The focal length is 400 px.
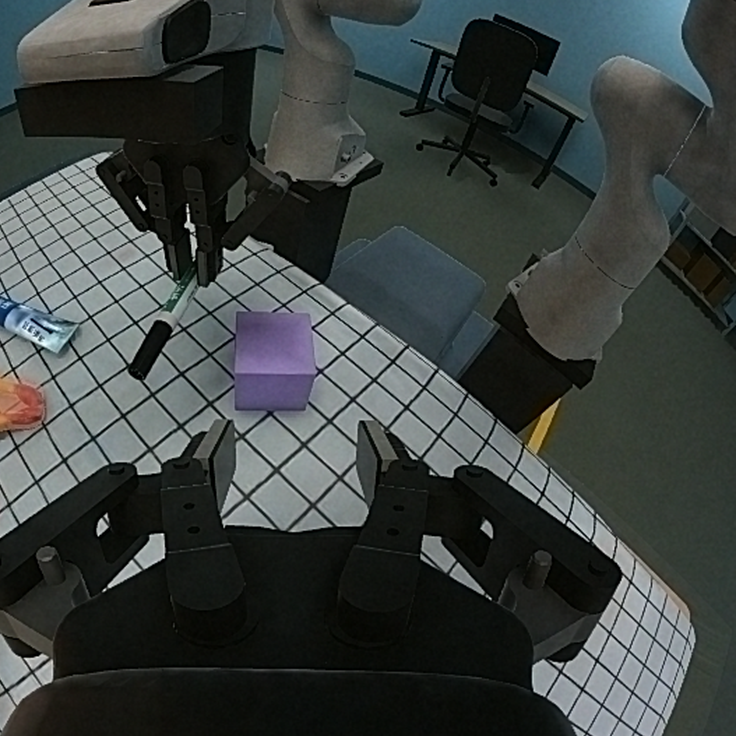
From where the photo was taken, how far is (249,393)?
0.35 meters

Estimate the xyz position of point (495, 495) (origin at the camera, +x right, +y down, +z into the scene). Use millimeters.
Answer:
(34, 33, 98)

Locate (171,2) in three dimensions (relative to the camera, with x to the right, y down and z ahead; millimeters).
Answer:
(-58, -124, 81)

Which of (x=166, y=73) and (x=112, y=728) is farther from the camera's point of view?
(x=166, y=73)

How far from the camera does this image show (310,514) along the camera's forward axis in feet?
1.11

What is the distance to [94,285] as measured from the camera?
409mm

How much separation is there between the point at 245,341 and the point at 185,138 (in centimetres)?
23.6

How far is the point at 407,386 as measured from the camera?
0.45m

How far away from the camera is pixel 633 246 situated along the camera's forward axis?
0.38 m

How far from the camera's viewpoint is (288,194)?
61.8 cm

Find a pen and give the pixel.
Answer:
[171,312]

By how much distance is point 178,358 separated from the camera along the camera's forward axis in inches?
15.28

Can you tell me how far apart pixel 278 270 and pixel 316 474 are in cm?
27.4

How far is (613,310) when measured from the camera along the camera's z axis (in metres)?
0.47

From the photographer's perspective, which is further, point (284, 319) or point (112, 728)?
point (284, 319)

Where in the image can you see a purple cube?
(282,355)

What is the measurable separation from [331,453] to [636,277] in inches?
16.54

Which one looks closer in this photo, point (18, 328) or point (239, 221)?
point (239, 221)

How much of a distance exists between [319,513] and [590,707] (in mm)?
393
